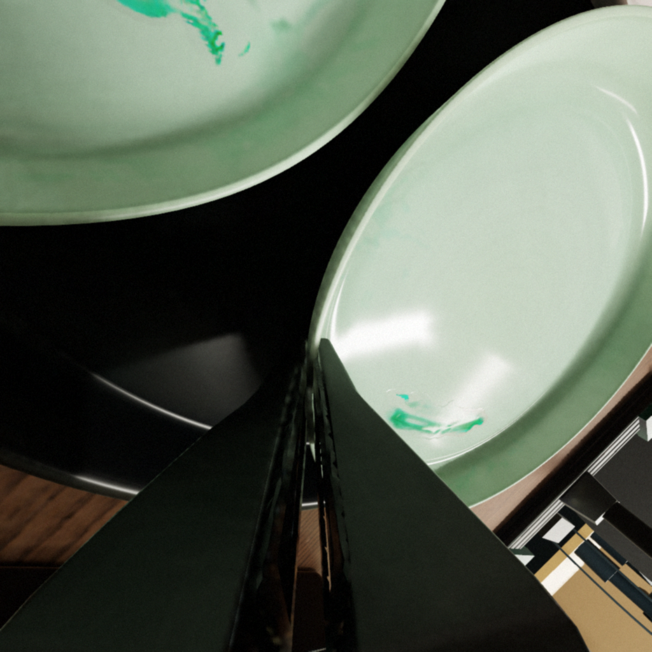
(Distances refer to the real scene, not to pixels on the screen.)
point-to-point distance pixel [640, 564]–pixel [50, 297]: 1.453 meters.
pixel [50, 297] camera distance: 0.081 meters.
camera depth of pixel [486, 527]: 0.037 meters.
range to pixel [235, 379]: 0.117 meters.
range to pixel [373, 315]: 0.107 meters.
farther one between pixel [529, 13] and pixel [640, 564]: Pixel [640, 564].
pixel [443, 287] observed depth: 0.114 meters.
